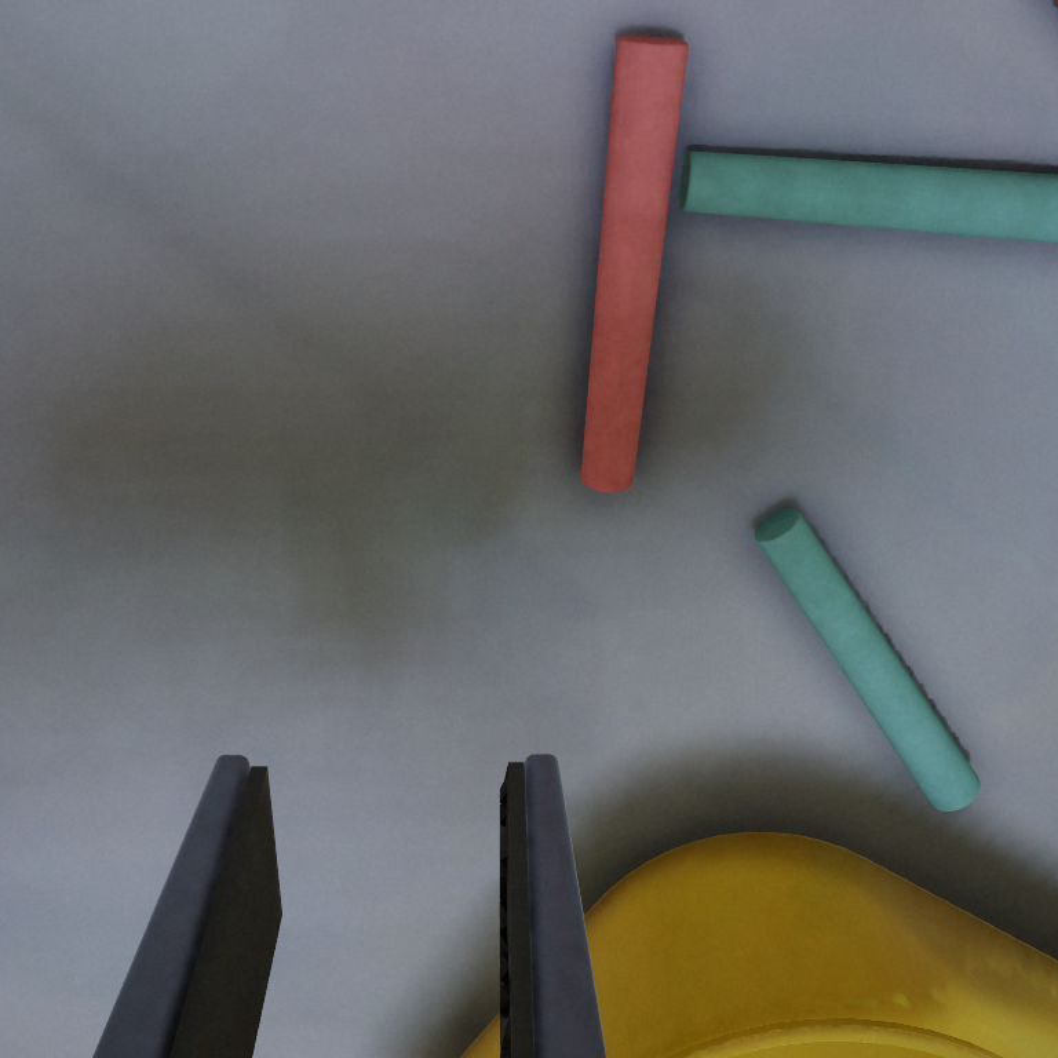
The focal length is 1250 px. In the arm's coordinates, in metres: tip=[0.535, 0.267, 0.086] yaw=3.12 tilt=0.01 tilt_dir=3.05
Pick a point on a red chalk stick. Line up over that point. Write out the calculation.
Red chalk stick: at (633, 288)
Spot straight below the gripper: (418, 548)
Error right in the image ~ 0.037 m
Error up in the image ~ 0.052 m
Image right, in the arm's axes = (cos(yaw), sin(yaw)) = (cos(3.12), sin(3.12)) = (-1.000, 0.022)
Image up, in the arm's axes = (-sin(yaw), cos(yaw)) = (-0.022, -1.000)
Move = error right * image right + error up * image up = 0.037 * (-1.000, 0.022) + 0.052 * (-0.022, -1.000) = (-0.038, -0.051) m
Target = tip + move = (0.535, 0.267) + (-0.038, -0.051) = (0.497, 0.216) m
Length of the move = sqrt((-0.038)**2 + (-0.051)**2) = 0.064 m
Lined up before the move (within 0.02 m)? 0.064 >= 0.02, so no
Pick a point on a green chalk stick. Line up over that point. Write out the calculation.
Green chalk stick: at (929, 203)
Spot straight below the gripper: (418, 548)
Error right in the image ~ 0.082 m
Error up in the image ~ 0.065 m
Image right, in the arm's axes = (cos(yaw), sin(yaw)) = (cos(3.12), sin(3.12)) = (-1.000, 0.022)
Image up, in the arm's axes = (-sin(yaw), cos(yaw)) = (-0.022, -1.000)
Move = error right * image right + error up * image up = 0.082 * (-1.000, 0.022) + 0.065 * (-0.022, -1.000) = (-0.083, -0.063) m
Target = tip + move = (0.535, 0.267) + (-0.083, -0.063) = (0.452, 0.204) m
Length of the move = sqrt((-0.083)**2 + (-0.063)**2) = 0.104 m
Lined up before the move (within 0.02 m)? 0.104 >= 0.02, so no
